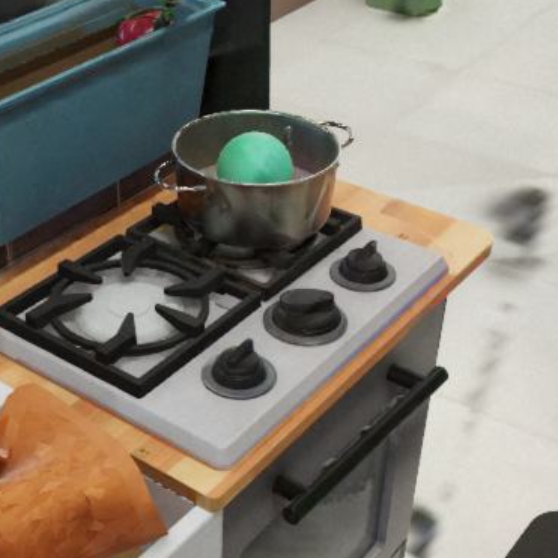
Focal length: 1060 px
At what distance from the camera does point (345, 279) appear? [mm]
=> Approximately 806mm.
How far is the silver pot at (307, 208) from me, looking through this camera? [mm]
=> Depth: 790mm.
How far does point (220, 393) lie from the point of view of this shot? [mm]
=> 686mm from the camera.
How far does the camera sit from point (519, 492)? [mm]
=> It's roughly 1469mm from the lens.
